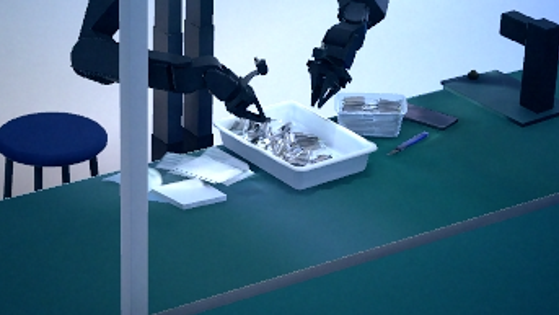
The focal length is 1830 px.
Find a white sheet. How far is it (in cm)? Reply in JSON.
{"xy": [209, 165], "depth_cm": 431.5}
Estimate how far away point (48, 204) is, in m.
4.138
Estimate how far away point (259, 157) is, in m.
4.325
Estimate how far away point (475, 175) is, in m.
4.348
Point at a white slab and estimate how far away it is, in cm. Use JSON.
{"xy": [181, 190], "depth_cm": 419.4}
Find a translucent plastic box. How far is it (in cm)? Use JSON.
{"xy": [388, 126], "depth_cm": 450.1}
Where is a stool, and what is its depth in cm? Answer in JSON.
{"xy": [82, 141], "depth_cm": 515.7}
